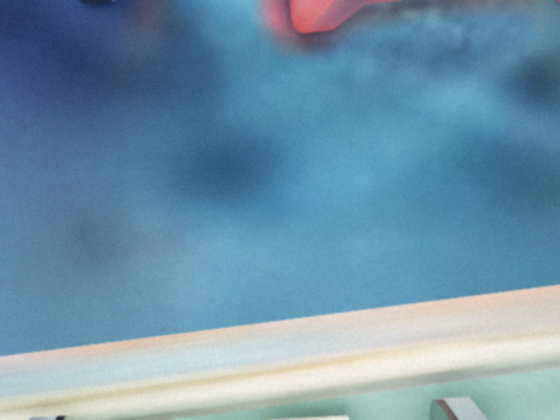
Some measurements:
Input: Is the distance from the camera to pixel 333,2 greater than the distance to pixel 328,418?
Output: yes
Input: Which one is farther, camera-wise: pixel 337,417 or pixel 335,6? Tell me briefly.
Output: Pixel 335,6 is deeper.
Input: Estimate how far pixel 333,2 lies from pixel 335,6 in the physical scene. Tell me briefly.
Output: Roughly 2.0 cm.
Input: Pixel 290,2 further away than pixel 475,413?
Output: yes
